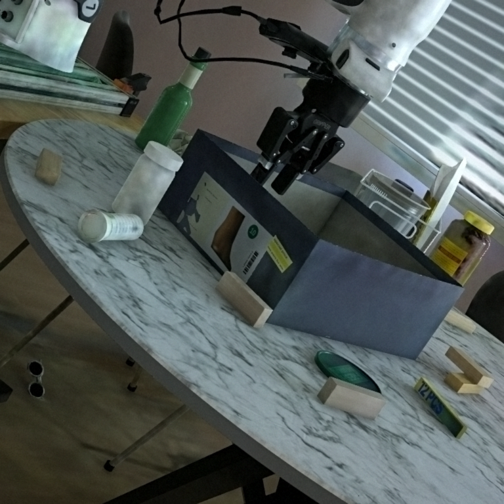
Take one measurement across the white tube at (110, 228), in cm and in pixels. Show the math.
True span ~ 2.8 cm
Edges: (110, 213), (110, 240)
Span in the image = 240 - 213 = 27 px
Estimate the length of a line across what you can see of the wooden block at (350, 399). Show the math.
True span ~ 2.8 cm
Edges: (347, 411), (356, 385)
Span in the image = sqrt((356 - 347)**2 + (411 - 385)**2) = 28 px
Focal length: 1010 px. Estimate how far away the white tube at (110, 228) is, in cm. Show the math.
Depth = focal length * true span / span in the image = 1010 * 2.8 / 27 = 104.7 cm
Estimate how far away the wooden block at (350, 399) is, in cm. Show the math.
Depth = focal length * true span / span in the image = 1010 * 2.8 / 28 = 101.0 cm
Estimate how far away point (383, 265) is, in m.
1.18
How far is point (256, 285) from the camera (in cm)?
115.5
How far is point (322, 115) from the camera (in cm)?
124.5
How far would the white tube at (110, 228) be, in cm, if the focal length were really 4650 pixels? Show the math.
Depth = focal length * true span / span in the image = 4650 * 2.8 / 27 = 482.2 cm
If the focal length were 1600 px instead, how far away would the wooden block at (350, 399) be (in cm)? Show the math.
Depth = focal length * true span / span in the image = 1600 * 2.8 / 28 = 160.0 cm
